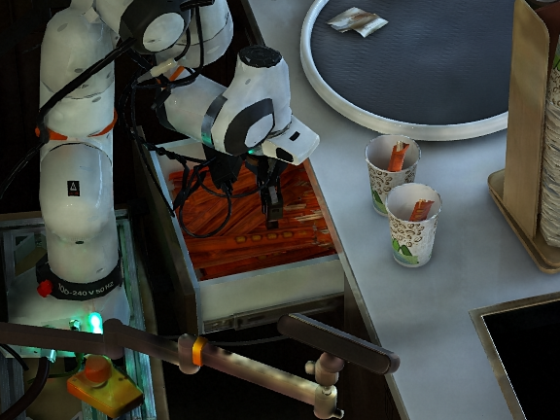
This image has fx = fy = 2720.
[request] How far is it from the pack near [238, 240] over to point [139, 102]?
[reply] Going straight from the pack near [238, 240] to point [139, 102] covers 2.5 feet.
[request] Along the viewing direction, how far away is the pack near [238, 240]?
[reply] In this image, the depth of the pack near [238, 240] is roughly 14.9 feet.
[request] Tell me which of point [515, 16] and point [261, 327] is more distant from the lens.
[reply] Of point [515, 16] and point [261, 327], the one sitting further away is point [261, 327].
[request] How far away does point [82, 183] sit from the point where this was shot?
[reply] Point [82, 183] lies at roughly 13.2 feet from the camera.
